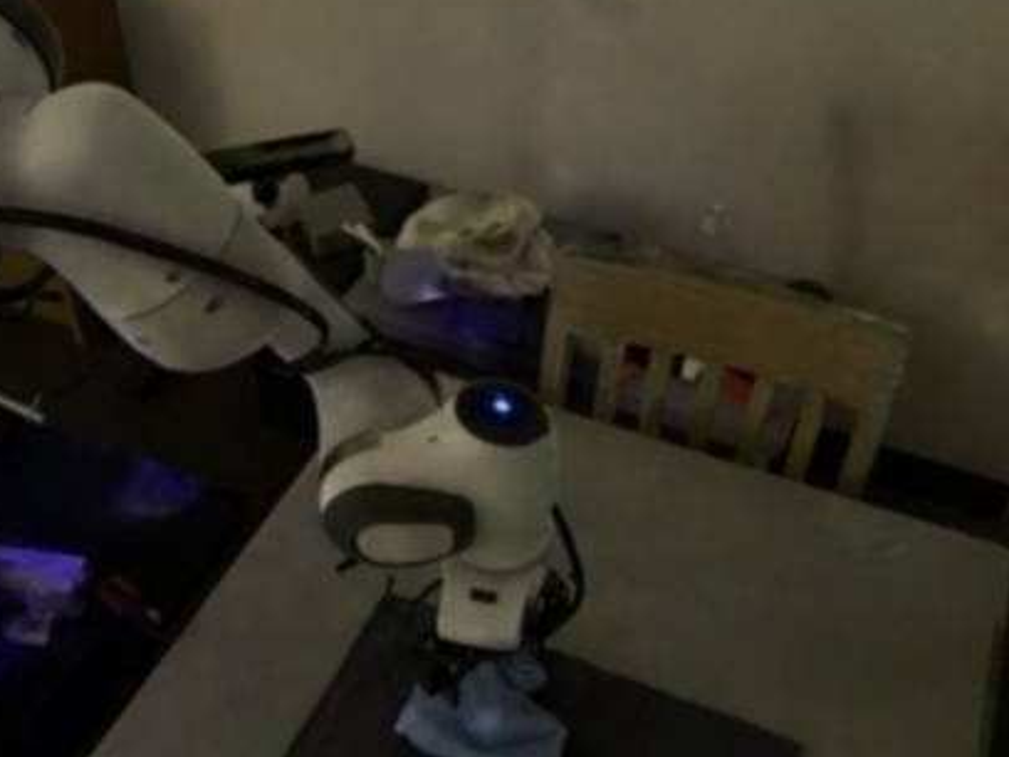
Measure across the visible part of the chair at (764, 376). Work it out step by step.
Real size ~ 41.7 cm
Edges: (546, 309), (889, 415)
Size in pixels = sqrt((889 - 546)**2 + (415 - 309)**2) = 359 px
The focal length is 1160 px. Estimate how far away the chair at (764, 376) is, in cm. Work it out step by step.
Depth = focal length * real size / size in pixels = 1160 * 41.7 / 359 = 134.7 cm
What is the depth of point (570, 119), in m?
2.10
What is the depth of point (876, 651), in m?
1.15
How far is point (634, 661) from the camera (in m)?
1.14
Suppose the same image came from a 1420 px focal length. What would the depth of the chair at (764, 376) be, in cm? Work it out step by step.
Depth = focal length * real size / size in pixels = 1420 * 41.7 / 359 = 164.9 cm
